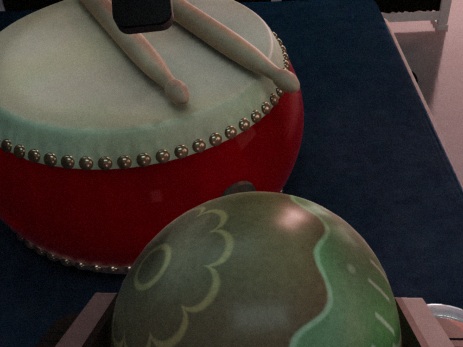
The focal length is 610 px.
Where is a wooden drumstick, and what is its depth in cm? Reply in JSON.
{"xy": [135, 48], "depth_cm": 39.2}
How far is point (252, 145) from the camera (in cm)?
38.8
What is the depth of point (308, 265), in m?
0.115
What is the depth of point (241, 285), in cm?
11.1
